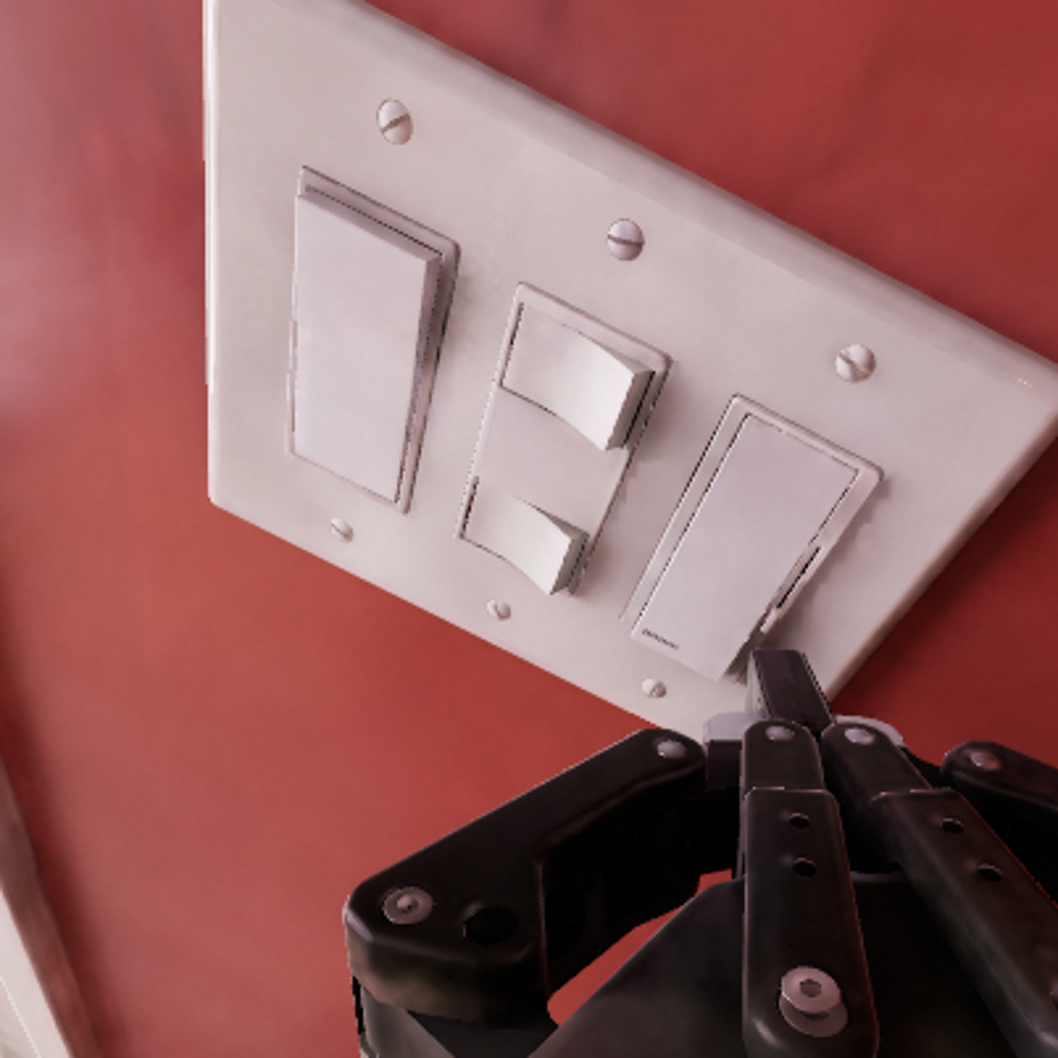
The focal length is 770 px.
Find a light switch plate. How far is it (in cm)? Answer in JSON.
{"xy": [848, 375], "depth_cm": 14.1}
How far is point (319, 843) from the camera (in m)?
0.32
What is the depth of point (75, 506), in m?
0.24
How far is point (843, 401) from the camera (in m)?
0.14
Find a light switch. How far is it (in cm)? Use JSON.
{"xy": [751, 538], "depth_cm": 16.4}
